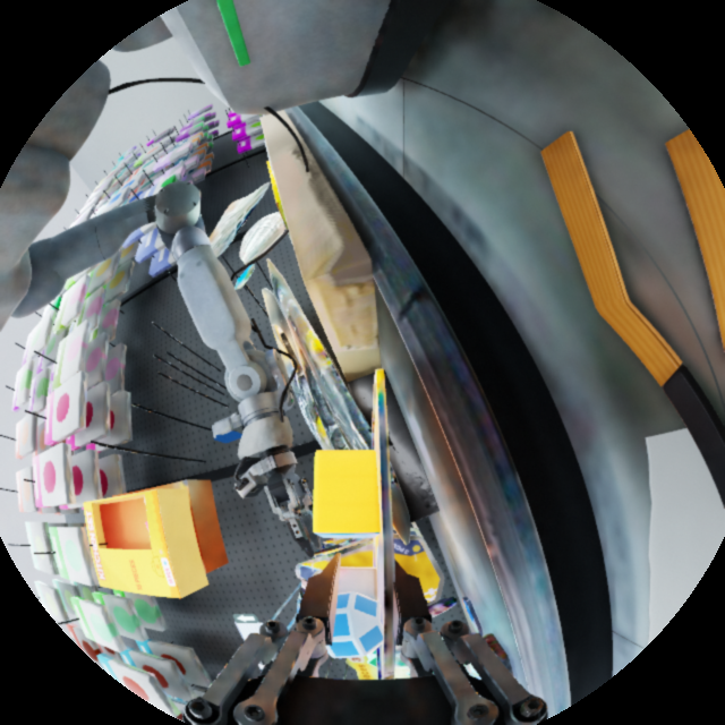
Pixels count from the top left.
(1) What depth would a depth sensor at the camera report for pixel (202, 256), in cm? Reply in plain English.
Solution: I'd say 37.7cm.
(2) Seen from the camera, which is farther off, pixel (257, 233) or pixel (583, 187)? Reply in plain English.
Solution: The more distant is pixel (257, 233).
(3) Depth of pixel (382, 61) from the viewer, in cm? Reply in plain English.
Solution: That's 15.6cm.
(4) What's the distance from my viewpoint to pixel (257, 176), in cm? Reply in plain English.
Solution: That's 122.0cm.
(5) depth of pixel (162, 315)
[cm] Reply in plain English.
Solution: 91.2cm from the camera.
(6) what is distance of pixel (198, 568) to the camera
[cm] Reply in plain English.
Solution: I'd estimate 30.4cm.
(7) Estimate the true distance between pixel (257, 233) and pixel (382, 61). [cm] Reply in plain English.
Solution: ~57.8cm
